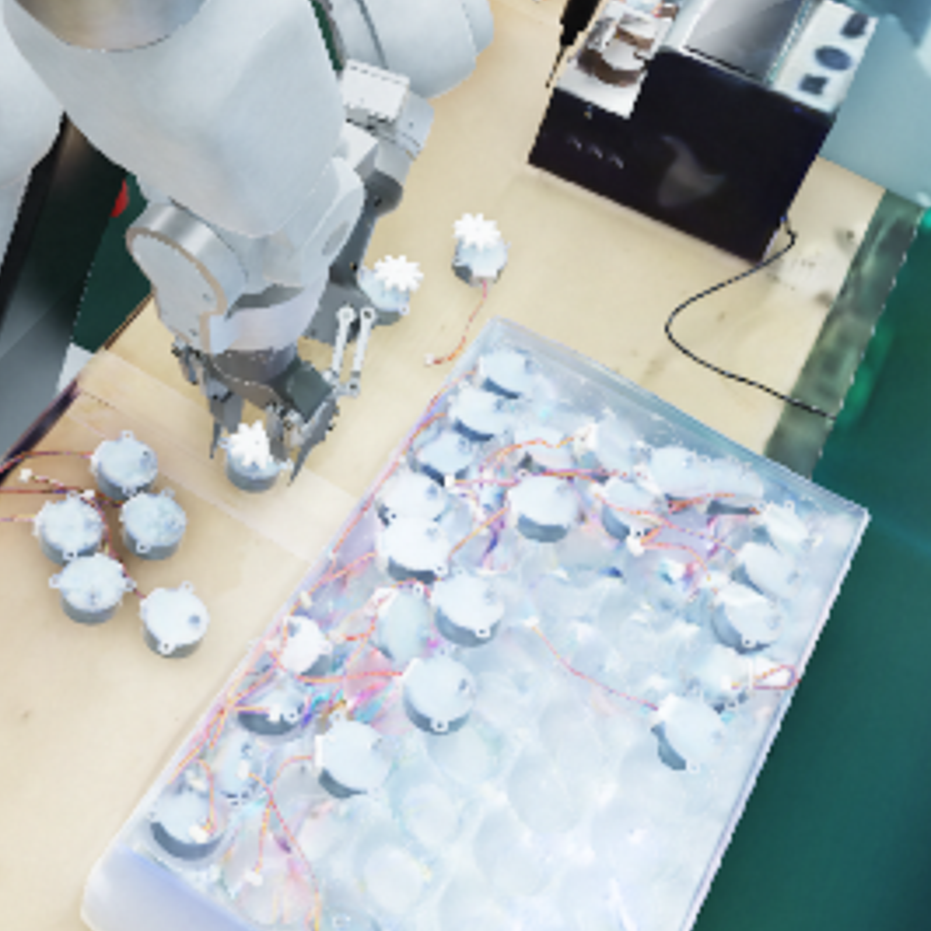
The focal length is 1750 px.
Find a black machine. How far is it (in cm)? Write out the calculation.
Position in the image: (680, 141)
Edges: (584, 40), (821, 144)
Size in the image = √((821 - 584)² + (144 - 40)²) = 259 px
True size ≈ 18.5 cm
Distance from the camera = focal length · true size / size in the image = 1750 · 18.5 / 259 = 125.0 cm
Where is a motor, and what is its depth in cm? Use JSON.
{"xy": [614, 449], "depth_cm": 103.9}
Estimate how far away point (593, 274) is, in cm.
126.8
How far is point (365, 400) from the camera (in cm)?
115.8
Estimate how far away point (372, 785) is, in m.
0.882
